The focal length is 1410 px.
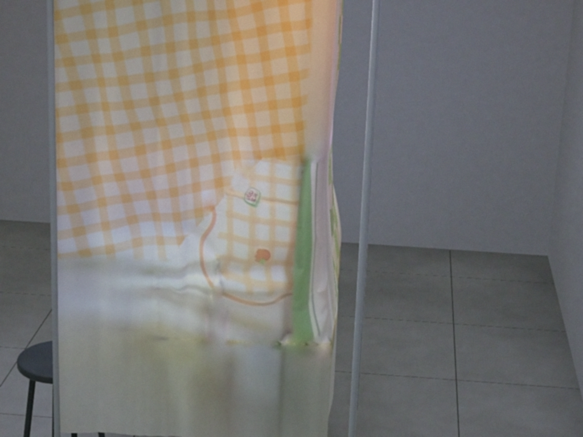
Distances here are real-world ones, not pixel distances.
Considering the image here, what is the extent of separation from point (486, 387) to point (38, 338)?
1.901 meters

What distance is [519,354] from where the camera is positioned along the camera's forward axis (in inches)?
237.88

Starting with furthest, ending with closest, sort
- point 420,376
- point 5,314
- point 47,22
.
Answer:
point 5,314 → point 420,376 → point 47,22

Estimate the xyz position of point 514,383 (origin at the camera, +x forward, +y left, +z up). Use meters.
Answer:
(5.761, -0.915, -0.675)

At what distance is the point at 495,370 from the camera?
587.1 cm

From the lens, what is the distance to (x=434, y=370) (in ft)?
19.204

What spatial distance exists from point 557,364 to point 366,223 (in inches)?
90.06

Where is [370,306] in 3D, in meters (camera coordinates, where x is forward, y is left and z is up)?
(6.496, -0.364, -0.406)

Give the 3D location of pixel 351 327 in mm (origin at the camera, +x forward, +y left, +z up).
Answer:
(6251, -267, -484)

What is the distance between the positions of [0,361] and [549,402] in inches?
87.90

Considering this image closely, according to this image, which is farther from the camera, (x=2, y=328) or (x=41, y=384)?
(x=2, y=328)

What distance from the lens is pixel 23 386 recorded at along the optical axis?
18.231 ft

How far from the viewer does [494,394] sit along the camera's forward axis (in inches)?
222.70

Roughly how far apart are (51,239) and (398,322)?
2.536m

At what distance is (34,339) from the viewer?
5.990m

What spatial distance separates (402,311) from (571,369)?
0.884 m

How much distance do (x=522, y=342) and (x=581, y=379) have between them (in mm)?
496

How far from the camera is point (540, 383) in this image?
5771 millimetres

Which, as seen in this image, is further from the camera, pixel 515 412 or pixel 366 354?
pixel 366 354

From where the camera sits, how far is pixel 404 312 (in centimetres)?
644.6

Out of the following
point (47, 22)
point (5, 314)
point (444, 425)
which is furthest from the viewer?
point (5, 314)

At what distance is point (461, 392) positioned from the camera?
5.655m

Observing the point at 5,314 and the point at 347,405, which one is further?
the point at 5,314
